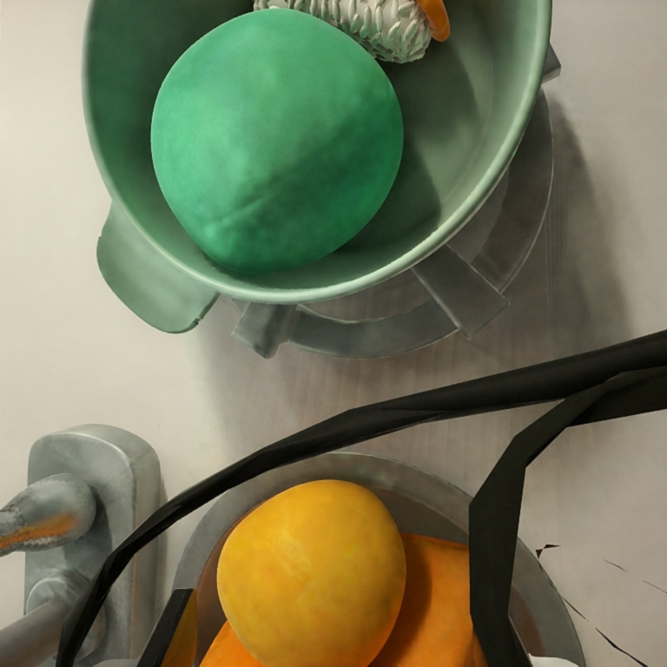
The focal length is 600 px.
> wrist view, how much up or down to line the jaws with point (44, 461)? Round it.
up: 0.02 m
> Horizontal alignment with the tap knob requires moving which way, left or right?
left
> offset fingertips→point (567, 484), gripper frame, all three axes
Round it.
right: 0.08 m, then up: 0.03 m, then forward: 0.02 m
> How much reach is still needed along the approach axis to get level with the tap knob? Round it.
0.04 m
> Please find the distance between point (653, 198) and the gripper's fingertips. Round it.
0.16 m
